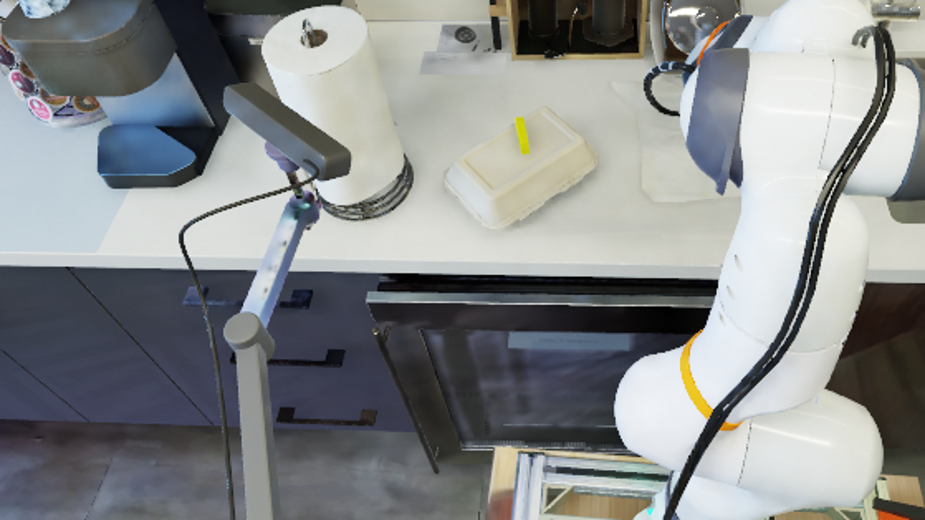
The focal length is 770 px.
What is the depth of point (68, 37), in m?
1.089
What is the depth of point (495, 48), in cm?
149.7
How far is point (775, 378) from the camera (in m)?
0.621
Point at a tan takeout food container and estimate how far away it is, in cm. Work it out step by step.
Pixel: (475, 184)
Endpoints: (463, 206), (575, 131)
Span in pixels = √((575 − 463)² + (206 − 131)²) = 135 px
Actual span ≈ 22.0 cm
Depth = focal length × actual span ÷ span in pixels = 770 × 22.0 ÷ 135 = 125.5 cm
